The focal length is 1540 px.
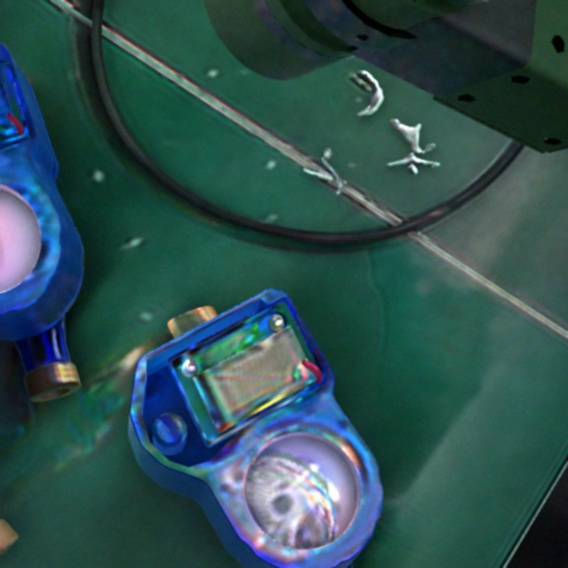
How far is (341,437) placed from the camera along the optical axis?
2.556 ft

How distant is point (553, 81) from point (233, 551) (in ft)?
1.162

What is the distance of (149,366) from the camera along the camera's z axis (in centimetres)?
80.0

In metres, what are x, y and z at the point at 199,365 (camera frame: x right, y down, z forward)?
(-0.043, 0.041, 0.780)

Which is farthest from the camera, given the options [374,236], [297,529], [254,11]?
[374,236]

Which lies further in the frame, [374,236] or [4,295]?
[374,236]

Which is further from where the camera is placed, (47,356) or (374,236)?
(374,236)

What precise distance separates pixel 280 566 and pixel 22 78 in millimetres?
294

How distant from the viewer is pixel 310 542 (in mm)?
776

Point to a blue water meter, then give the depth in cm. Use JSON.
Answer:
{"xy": [210, 431], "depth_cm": 77.5}

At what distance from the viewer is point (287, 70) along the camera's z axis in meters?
0.556

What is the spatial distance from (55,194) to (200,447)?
0.510 ft

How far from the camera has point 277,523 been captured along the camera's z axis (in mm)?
777

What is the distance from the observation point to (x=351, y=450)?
77.8 centimetres

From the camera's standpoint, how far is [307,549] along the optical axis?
2.506 feet

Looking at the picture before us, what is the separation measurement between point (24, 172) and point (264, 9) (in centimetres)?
29.4

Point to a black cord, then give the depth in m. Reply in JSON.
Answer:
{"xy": [231, 217], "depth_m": 0.905}

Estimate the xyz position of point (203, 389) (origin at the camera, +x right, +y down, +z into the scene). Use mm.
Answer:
(-40, 53, 773)

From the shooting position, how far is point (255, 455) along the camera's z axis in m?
0.773
